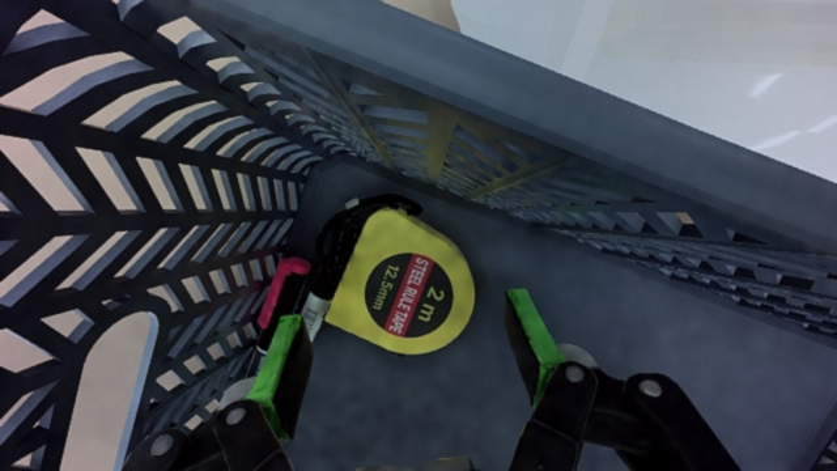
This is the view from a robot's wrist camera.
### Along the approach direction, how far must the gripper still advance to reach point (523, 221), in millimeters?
18

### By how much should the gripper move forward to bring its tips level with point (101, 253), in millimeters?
39

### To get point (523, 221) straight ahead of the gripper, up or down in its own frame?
up

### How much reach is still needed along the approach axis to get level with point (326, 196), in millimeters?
35

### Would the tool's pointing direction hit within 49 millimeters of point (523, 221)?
no

